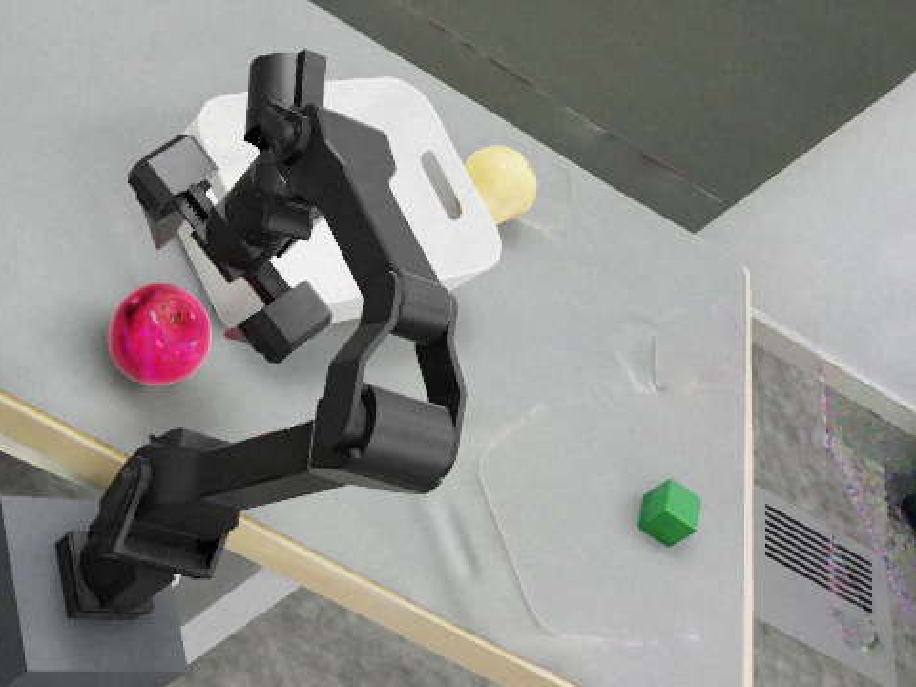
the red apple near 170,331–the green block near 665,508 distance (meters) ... 0.6
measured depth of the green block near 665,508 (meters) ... 1.9
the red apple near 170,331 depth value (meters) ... 1.6
